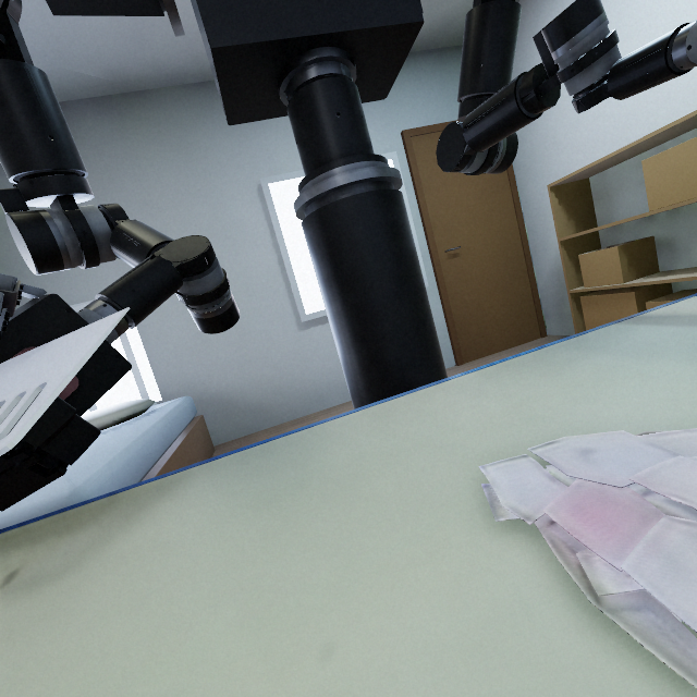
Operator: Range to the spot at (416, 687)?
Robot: 6.8 centimeters
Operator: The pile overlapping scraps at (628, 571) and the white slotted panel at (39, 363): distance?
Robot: 29.1 centimeters
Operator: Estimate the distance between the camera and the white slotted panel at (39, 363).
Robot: 21.6 centimeters
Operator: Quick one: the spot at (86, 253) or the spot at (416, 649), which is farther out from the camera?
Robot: the spot at (86, 253)
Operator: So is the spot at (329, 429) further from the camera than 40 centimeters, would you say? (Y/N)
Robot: N
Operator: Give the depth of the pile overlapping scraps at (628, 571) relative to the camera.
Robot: 7.0 centimeters
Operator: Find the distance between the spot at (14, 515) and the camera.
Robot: 107.3 centimeters
